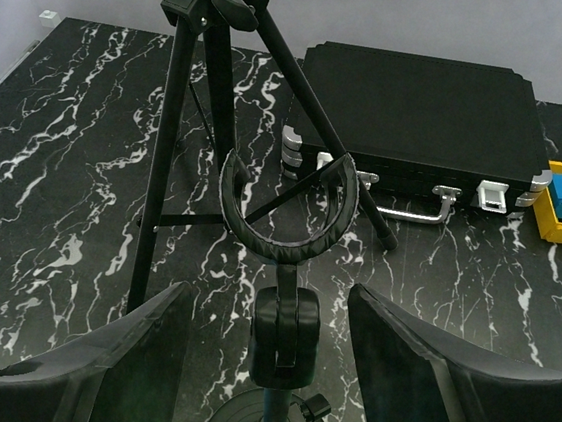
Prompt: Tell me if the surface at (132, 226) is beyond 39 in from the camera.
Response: No

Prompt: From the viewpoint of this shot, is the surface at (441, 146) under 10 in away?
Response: No

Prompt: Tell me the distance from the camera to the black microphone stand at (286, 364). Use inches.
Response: 4.7 in

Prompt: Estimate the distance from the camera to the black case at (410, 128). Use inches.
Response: 20.3 in

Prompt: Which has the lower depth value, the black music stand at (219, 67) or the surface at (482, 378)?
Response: The surface at (482, 378)

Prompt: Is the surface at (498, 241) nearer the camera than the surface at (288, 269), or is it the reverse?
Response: The surface at (288, 269)

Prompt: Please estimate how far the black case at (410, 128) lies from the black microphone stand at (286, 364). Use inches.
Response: 17.5 in

